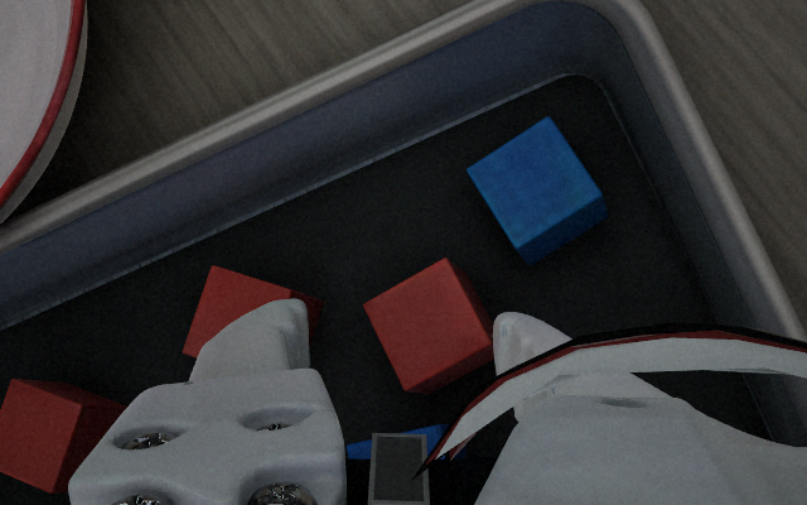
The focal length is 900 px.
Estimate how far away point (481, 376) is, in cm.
18.9
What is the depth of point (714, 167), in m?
0.160
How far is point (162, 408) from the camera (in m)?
0.078
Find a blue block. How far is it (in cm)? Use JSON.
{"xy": [536, 184], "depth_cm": 17.5}
